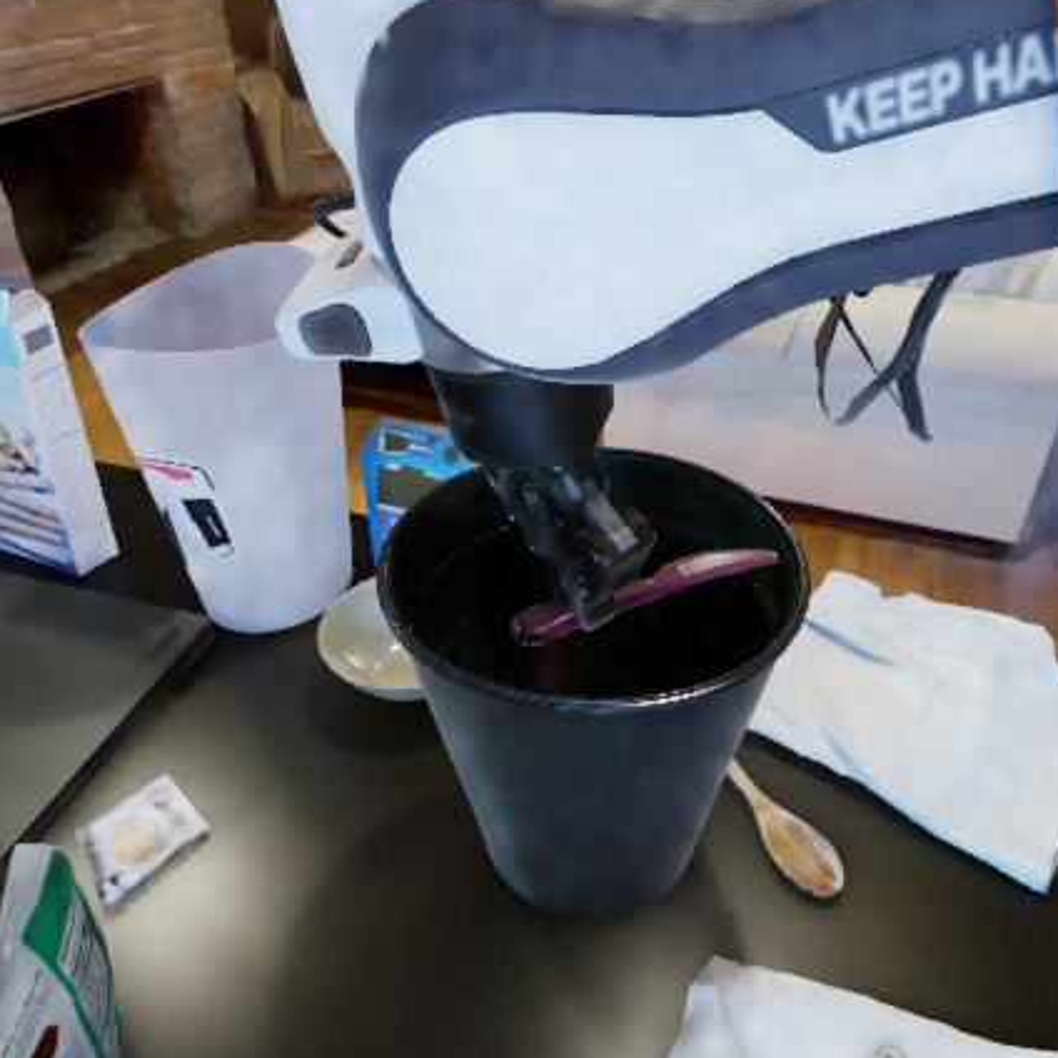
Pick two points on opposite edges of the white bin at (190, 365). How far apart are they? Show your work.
Physical size ≈ 18.4 cm
Edges: (149, 486), (341, 398)
Size in the image = √((341 - 149)² + (486 - 398)²) = 211 px
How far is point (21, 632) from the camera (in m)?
0.902
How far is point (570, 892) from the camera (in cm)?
66.0
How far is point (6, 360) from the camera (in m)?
0.874
